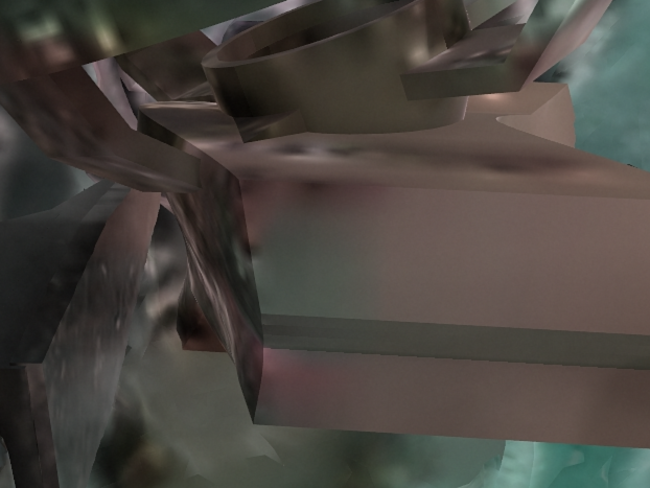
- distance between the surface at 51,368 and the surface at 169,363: 15 centimeters
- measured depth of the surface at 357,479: 20 centimeters
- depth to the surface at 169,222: 22 centimeters
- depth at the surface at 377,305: 9 centimeters
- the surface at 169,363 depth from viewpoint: 23 centimeters
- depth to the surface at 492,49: 10 centimeters
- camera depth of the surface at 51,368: 8 centimeters
